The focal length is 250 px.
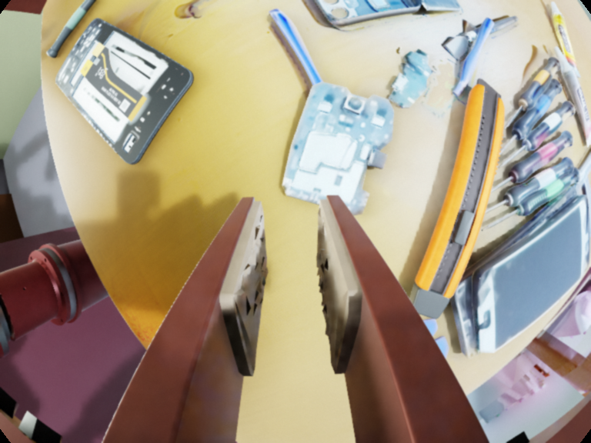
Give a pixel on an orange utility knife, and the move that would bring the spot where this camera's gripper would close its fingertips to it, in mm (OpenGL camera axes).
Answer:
(482, 125), offset (118, 63, -44)

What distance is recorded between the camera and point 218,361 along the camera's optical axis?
2.9 centimetres

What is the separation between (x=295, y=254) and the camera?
0.15 m

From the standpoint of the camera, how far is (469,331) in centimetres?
13.6

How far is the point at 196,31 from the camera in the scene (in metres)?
0.13

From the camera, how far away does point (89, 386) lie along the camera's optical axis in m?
0.43

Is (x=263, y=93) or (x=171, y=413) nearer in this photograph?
(x=171, y=413)

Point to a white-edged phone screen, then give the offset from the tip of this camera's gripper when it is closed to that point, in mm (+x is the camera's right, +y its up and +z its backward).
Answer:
(556, 255), offset (205, -23, -44)

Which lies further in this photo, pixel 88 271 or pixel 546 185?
pixel 88 271

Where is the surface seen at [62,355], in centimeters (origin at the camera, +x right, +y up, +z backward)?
(-66.7, -38.5, -41.1)

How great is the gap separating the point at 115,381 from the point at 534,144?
1021 mm

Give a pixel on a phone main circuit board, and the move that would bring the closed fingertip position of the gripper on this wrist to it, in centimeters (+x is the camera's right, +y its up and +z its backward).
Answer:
[323,141], offset (1.6, 4.7, -5.7)

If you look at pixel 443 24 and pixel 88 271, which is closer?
pixel 443 24

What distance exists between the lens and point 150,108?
13.3 cm

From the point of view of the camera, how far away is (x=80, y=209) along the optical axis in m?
0.15

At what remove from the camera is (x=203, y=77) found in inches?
5.29

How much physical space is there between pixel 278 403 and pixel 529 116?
0.976 feet

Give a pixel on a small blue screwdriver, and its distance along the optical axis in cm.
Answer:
(518, 128), 11.8 cm

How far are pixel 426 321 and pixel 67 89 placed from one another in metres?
0.35

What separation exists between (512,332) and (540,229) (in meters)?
0.08

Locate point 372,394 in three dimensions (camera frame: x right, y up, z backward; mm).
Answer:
(10, -22, -25)

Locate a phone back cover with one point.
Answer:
(362, 11)
